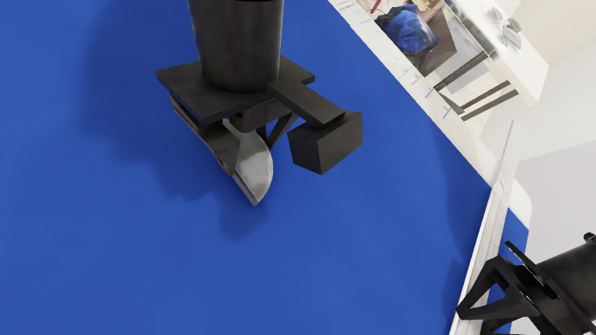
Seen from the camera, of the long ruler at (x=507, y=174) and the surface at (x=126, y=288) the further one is the long ruler at (x=507, y=174).
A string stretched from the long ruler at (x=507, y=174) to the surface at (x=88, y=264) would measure 63.9 cm.
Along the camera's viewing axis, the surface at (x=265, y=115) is 17.2 cm out.
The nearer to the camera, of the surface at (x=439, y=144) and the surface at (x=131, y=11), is the surface at (x=131, y=11).
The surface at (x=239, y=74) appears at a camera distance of 14.0 cm.
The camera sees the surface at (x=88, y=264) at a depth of 17.3 cm.
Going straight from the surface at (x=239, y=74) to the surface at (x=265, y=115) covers 3.9 cm.
